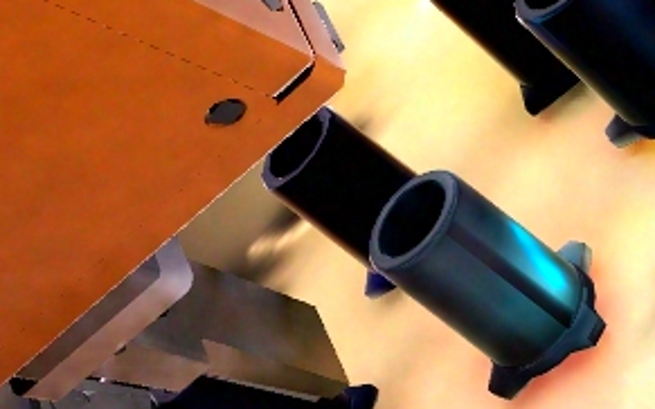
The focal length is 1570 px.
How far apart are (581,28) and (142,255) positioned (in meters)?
0.10

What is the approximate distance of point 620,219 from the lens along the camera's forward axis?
0.26 meters

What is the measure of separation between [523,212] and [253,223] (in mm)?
91

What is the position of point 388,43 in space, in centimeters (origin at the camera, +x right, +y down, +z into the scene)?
(1.4, -3.7, 35.7)

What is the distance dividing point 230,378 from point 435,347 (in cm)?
5.1

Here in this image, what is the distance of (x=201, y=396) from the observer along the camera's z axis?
0.826 ft

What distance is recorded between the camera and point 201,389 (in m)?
0.25

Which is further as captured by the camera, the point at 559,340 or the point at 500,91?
the point at 500,91

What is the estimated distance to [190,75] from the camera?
15.3cm

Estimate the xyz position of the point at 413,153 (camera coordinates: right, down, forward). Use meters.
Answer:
(0.018, -0.010, 0.321)

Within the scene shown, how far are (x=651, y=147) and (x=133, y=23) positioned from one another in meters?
0.14

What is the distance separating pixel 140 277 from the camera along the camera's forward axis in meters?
0.18

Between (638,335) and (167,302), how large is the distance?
3.28 inches

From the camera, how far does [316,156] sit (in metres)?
0.28

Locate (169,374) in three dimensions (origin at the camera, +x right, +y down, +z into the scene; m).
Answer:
(-0.022, 0.024, 0.220)

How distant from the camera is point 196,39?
0.15 meters

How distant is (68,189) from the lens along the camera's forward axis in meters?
0.16

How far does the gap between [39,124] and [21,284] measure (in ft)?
0.09

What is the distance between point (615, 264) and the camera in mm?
254
